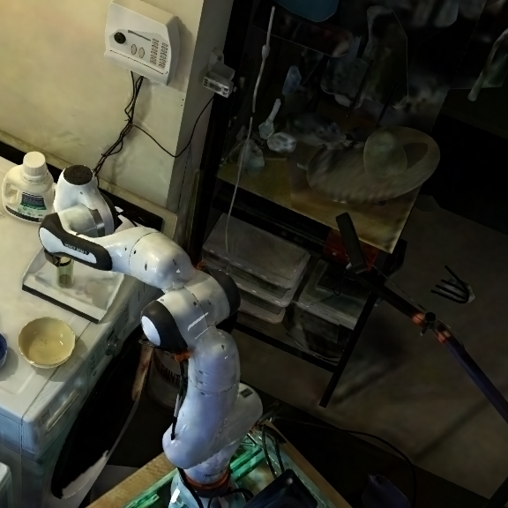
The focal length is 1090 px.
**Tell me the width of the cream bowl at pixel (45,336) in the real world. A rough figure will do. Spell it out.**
Fourteen centimetres.

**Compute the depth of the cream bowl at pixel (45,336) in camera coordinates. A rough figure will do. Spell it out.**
Two hundred seventy-eight centimetres.

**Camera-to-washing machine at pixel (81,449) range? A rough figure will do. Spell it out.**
Two hundred ninety-seven centimetres.

